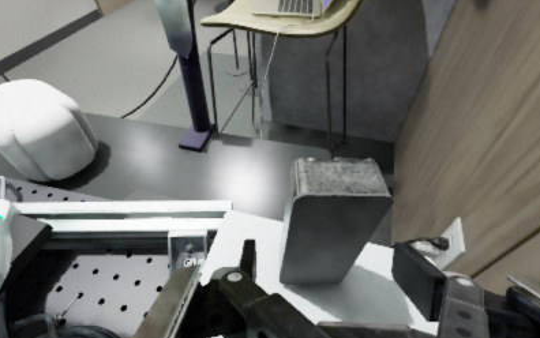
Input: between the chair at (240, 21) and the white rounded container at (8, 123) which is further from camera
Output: The chair
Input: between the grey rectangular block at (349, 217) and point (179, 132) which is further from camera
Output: Point (179, 132)
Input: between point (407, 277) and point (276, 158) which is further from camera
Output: Point (276, 158)
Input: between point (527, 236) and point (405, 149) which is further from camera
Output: Point (405, 149)
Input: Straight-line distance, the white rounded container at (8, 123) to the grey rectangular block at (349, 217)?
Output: 40.0 cm
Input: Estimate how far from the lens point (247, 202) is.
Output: 36.3 cm
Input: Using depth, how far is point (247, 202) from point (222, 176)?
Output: 5.9 cm
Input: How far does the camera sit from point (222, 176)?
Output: 39.4 cm
